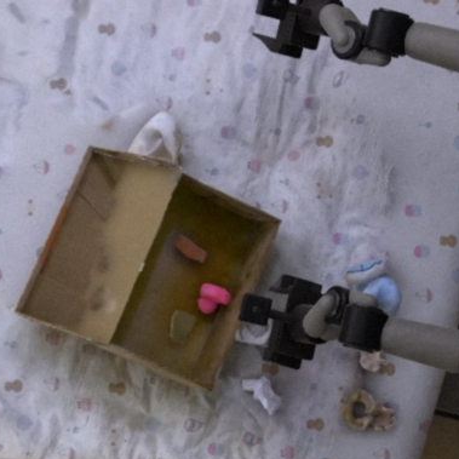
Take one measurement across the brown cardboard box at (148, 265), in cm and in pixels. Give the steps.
Real size ≈ 29.9 cm
Edges: (112, 352), (187, 173)
Apparent size = √((187 − 112)² + (352 − 173)²) = 194 px
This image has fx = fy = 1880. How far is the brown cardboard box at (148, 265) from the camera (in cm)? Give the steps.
Depth = focal length × real size / apparent size = 1880 × 29.9 / 194 = 289.8 cm
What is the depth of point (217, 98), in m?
2.96
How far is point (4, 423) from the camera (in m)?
2.86
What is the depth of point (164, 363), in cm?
291.6
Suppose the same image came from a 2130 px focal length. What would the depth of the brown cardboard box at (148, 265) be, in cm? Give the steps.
Depth = focal length × real size / apparent size = 2130 × 29.9 / 194 = 328.3 cm
